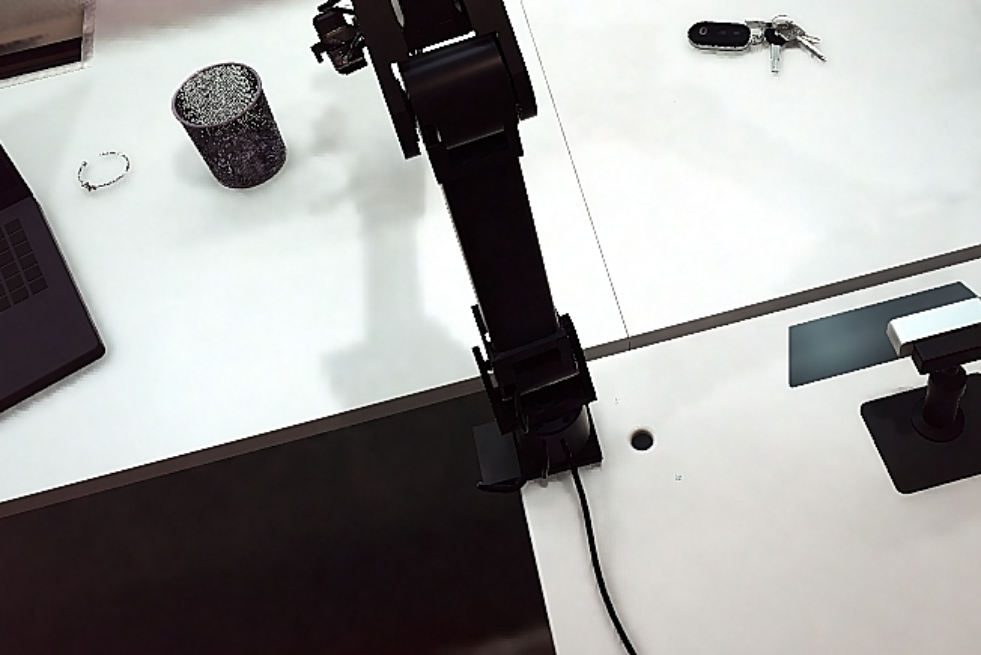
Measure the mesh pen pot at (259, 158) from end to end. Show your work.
Real size ≈ 12.9 cm
Opposite edges: (199, 69), (270, 177)
Size in pixels = sqrt((270 - 199)^2 + (177 - 69)^2) = 129 px
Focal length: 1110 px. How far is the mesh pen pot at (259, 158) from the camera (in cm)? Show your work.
Depth = focal length * real size / size in pixels = 1110 * 12.9 / 129 = 111.0 cm
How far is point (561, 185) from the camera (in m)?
1.106
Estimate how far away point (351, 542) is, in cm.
170.1
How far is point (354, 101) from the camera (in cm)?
121.3
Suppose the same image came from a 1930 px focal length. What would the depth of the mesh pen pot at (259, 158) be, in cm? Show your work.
Depth = focal length * real size / size in pixels = 1930 * 12.9 / 129 = 193.0 cm
